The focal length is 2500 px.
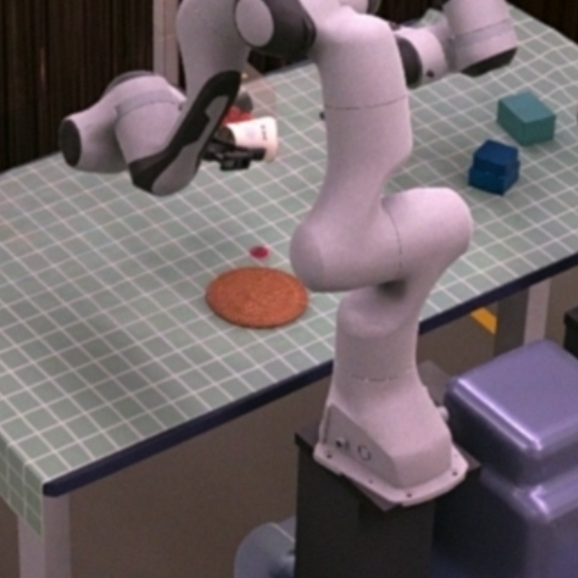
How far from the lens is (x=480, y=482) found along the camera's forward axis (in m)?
3.542

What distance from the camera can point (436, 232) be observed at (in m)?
3.266

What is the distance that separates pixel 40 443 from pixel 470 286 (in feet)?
2.415

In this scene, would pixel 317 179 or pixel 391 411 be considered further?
pixel 317 179

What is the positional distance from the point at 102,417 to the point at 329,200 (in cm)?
52.4

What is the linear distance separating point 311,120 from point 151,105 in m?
0.714

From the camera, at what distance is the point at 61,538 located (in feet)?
13.030

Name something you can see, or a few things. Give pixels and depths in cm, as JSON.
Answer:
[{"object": "blue box", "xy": [492, 161], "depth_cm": 398.3}, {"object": "brown woven round coaster", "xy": [240, 288], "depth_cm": 377.6}, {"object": "white paper cup", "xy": [248, 137], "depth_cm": 374.5}]

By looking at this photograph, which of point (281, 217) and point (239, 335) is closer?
point (239, 335)

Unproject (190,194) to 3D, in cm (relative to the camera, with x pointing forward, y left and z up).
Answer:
(398.8, 15.7, 15.0)

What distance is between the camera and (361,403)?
3382mm

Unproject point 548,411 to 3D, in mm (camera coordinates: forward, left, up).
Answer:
(3519, -366, -173)

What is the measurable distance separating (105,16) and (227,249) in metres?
0.974

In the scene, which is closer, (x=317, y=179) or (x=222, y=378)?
(x=222, y=378)

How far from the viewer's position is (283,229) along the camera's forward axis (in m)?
3.917

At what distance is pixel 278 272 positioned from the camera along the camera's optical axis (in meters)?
3.811

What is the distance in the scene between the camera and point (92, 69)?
4.716 m

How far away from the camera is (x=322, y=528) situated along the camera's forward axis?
354.5 cm
